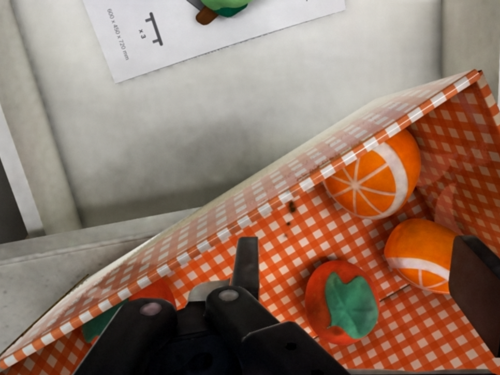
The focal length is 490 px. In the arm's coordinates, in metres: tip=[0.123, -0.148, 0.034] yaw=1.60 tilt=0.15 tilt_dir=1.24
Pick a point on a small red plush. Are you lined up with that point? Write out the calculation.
Small red plush: at (341, 311)
Spot straight below the gripper: (292, 165)
Offset right in the image ~ 0.029 m
Offset up in the image ~ -0.090 m
Image right, in the arm's axes = (cos(yaw), sin(yaw)) = (cos(1.60), sin(1.60)) = (-0.029, 1.000)
Image up, in the arm's axes = (-sin(yaw), cos(yaw)) = (-1.000, -0.029)
Move = offset right * image right + offset up * image up = 0.029 * (-0.029, 1.000) + (-0.090) * (-1.000, -0.029) = (0.089, 0.032) m
Target = tip + move = (0.123, -0.148) + (0.089, 0.032) = (0.212, -0.116) m
Length of the move = sqrt(0.089**2 + 0.032**2) = 0.095 m
Lined up (within 0.02 m)? 0.095 >= 0.02, so no
